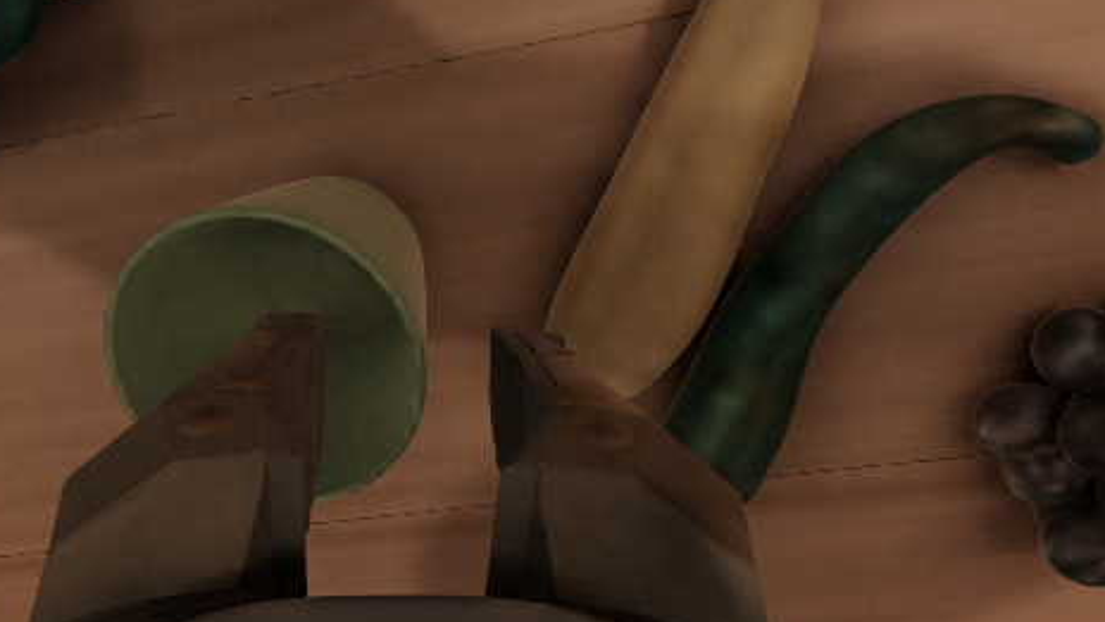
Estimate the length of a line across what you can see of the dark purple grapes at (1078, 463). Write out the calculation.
True size ≈ 7.8 cm
Edge pixels: (1078, 308), (1078, 583)
Apparent size = 583 - 308 = 275 px
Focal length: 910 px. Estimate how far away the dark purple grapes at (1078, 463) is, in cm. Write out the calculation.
Distance from the camera = focal length · true size / apparent size = 910 · 7.8 / 275 = 25.8 cm
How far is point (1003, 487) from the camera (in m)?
0.289
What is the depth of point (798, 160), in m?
0.258
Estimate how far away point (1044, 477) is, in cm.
26.2
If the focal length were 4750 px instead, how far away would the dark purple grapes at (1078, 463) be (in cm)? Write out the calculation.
Distance from the camera = focal length · true size / apparent size = 4750 · 7.8 / 275 = 134.7 cm
